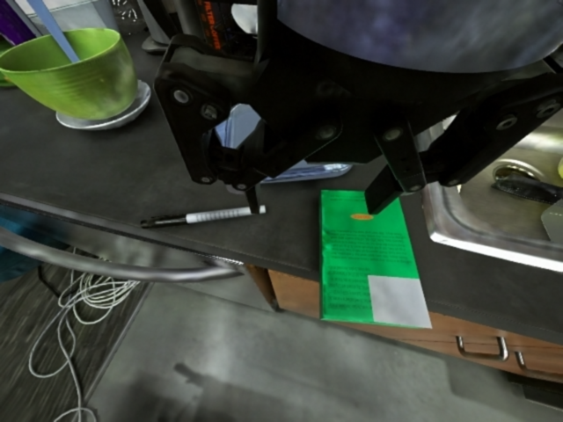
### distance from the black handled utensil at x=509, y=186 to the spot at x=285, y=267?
The estimated distance from the spot at x=285, y=267 to the black handled utensil at x=509, y=186 is 48.5 cm.

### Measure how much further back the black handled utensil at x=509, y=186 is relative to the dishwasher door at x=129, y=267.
Relative to the camera, the black handled utensil at x=509, y=186 is deeper than the dishwasher door at x=129, y=267 by 10.5 cm.

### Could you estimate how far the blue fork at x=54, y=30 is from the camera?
Seen from the camera, the blue fork at x=54, y=30 lies at a depth of 28.7 cm.

